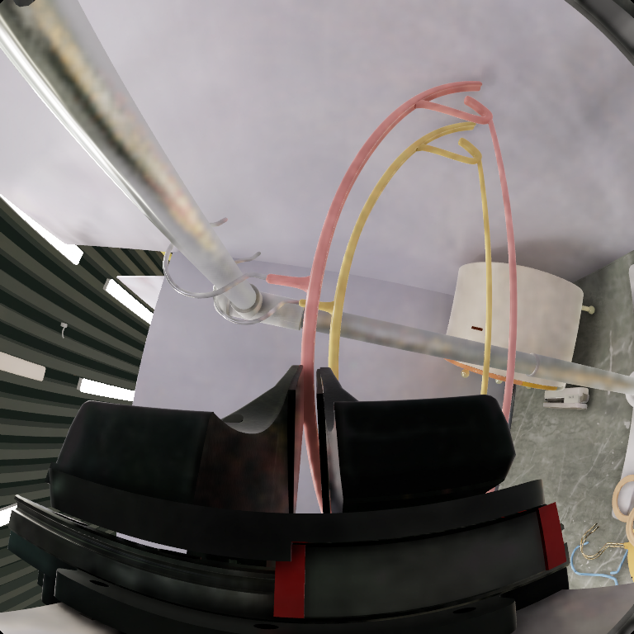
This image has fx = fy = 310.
[request] What's the distance from my viewpoint to the surface at (551, 529)? No need to be exact. Don't use digits.
[reply] Two centimetres
[request] How much is the distance from the pink hanger at (322, 253) to the clothes rack at (101, 111)? No need to be exact. Don't use digits.
[reply] Twelve centimetres
[request] how far between the surface at (460, 314) and the yellow hanger at (416, 146)
No need to be exact. Don't use digits.
[reply] Thirty-one centimetres
[request] Distance, the surface at (586, 528) to the surface at (345, 454)? No need to be exact. Don't use digits.
[reply] Fifty-seven centimetres
[request] How far is it from the surface at (253, 403) over to the surface at (242, 631)? No need to be exact. Don't use digits.
[reply] Seven centimetres
[request] How far is the yellow hanger at (416, 146) from where the picture was taken? No need to be exact. Don't use digits.
[reply] Twenty-two centimetres
[request] Which is closest to the camera between the clothes rack at (101, 111) and the pink hanger at (322, 253)?
[reply] The clothes rack
